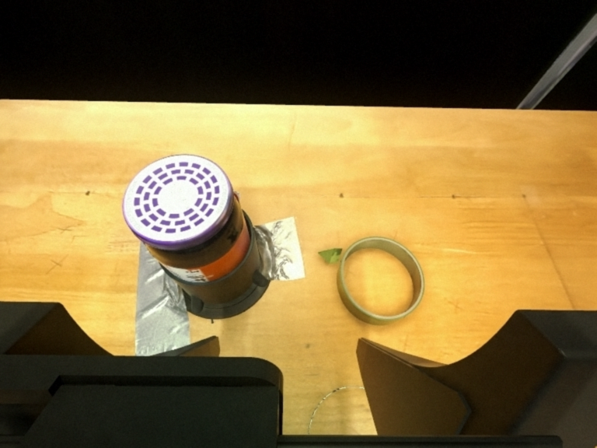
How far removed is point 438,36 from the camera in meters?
0.600

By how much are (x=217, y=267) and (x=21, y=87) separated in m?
0.831

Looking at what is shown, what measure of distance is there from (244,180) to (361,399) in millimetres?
255

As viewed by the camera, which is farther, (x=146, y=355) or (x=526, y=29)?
(x=526, y=29)

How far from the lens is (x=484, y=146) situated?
0.388m

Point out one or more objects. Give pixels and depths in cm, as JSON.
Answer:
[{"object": "tape roll", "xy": [369, 318], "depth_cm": 26.5}, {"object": "black holder", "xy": [247, 285], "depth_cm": 27.5}]

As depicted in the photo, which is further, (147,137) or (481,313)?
(147,137)

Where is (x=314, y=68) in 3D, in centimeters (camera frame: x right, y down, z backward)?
(3.7, -35.7, -67.1)

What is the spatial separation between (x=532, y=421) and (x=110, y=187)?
15.58 inches

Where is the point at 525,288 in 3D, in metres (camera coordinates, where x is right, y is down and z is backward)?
(0.235, 0.067, -0.303)

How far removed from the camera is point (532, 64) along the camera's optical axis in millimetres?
626

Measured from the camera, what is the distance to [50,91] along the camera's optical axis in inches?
27.72

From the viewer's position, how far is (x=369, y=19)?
0.568m

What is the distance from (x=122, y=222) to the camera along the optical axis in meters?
0.321

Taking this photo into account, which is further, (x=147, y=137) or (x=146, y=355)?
(x=147, y=137)

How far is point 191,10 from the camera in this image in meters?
0.510

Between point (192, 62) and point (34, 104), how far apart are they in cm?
30.1

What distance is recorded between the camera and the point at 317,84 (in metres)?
0.708
